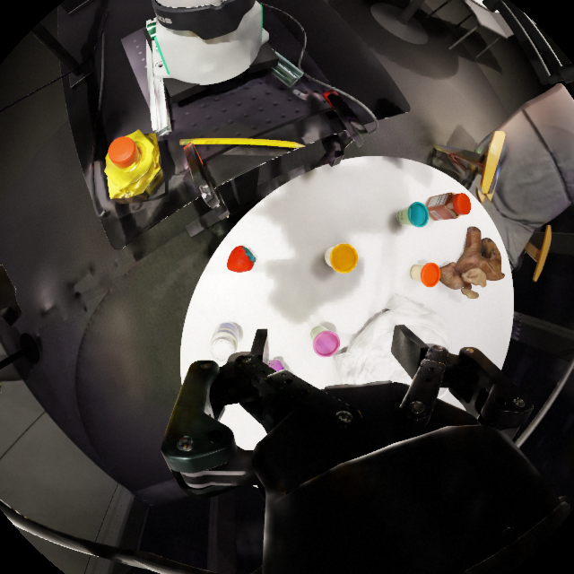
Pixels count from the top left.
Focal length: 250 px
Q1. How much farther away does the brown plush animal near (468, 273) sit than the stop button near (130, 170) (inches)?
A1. 8.3

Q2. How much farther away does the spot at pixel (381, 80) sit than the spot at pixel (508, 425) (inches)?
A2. 11.1

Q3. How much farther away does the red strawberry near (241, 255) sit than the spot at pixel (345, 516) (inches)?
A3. 14.6

